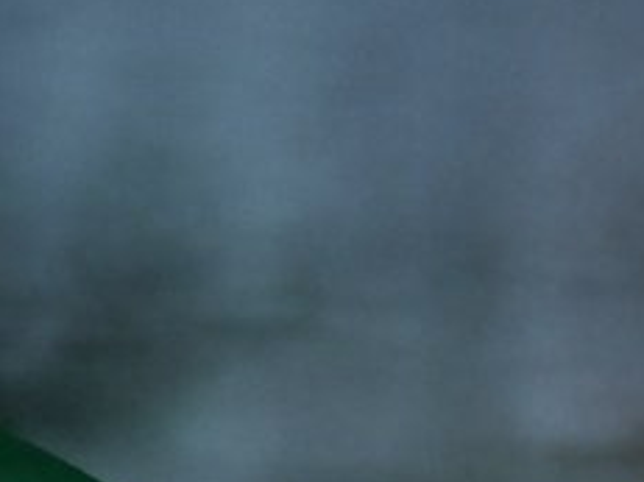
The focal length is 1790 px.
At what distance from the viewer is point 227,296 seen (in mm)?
122

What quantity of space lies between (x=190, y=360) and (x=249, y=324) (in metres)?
0.013

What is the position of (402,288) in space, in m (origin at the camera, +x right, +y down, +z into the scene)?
(0.005, 0.003, 0.116)

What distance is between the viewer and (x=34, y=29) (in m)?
0.083

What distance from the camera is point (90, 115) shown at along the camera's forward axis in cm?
9.3

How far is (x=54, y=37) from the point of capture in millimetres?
84

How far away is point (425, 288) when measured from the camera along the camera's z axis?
0.381 feet

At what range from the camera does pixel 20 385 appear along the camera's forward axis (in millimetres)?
152

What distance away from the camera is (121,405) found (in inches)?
6.13

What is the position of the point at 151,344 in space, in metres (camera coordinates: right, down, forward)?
(-0.013, 0.008, 0.135)

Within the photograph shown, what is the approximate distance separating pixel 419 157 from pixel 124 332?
4.5 centimetres

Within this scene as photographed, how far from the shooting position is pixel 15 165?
0.331 feet

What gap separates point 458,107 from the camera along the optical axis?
8.7 cm

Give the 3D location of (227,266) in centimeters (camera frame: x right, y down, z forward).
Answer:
(-0.6, 0.2, 11.5)
